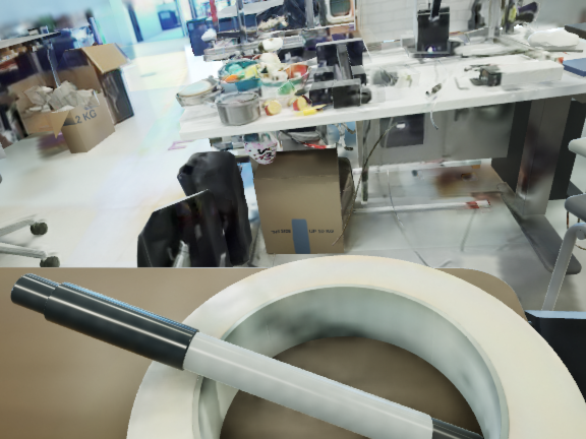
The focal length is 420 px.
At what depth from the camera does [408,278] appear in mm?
143

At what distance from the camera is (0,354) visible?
17.0 centimetres

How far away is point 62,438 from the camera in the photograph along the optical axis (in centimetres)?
13.3

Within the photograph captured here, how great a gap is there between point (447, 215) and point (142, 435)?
1.753m

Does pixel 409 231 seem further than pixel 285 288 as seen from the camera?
Yes

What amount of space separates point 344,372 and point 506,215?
1.741 m

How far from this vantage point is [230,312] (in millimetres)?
139

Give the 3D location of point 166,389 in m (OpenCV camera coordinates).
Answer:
(-0.035, 0.048, 0.115)

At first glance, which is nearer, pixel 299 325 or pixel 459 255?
pixel 299 325

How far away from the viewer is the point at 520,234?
1567 mm

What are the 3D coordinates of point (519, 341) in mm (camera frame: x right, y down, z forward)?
(61, 33, 116)

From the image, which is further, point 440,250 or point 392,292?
point 440,250

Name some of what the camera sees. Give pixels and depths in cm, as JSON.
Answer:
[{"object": "marker", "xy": [219, 362], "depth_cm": 11.1}, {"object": "cream tape roll", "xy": [385, 300], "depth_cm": 14.1}]

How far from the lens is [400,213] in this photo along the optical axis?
1778 mm

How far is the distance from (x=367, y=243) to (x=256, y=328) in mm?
1516

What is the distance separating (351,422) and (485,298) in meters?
0.057

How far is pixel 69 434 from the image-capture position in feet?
0.441

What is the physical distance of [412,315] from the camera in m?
0.138
